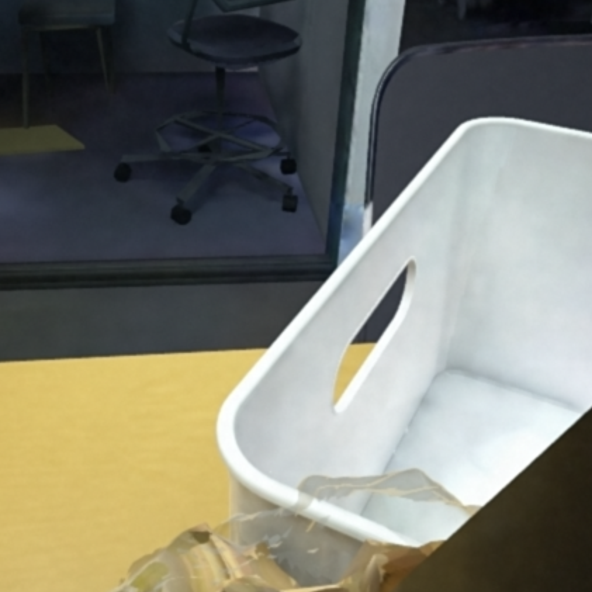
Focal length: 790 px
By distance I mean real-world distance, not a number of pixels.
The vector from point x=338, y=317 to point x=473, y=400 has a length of 21.3cm.
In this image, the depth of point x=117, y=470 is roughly 40.9cm.
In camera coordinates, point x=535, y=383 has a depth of 47.4cm.
